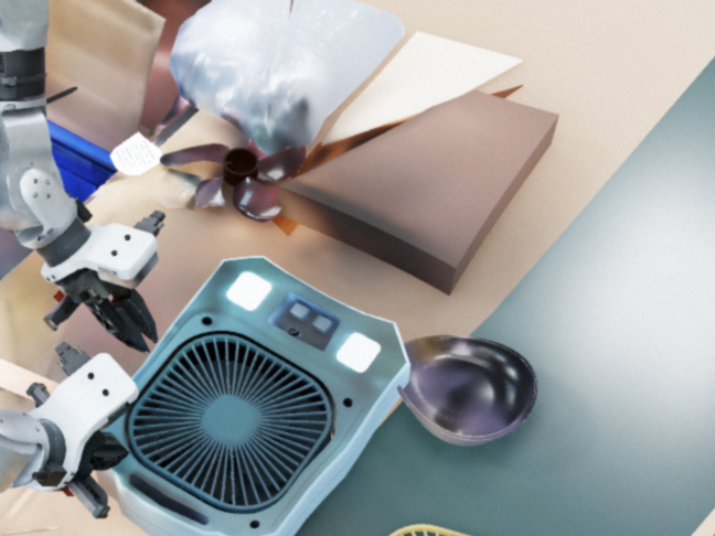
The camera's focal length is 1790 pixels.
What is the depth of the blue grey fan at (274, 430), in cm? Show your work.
Physical size ≈ 20.6 cm
Endpoints: (155, 347), (343, 478)
Apparent size = sqrt((343 - 155)^2 + (478 - 347)^2) = 229 px
Distance = focal length * physical size / apparent size = 1790 * 20.6 / 229 = 161.0 cm
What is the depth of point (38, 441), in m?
1.383
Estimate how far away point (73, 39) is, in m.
1.907
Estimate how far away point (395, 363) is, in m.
1.613
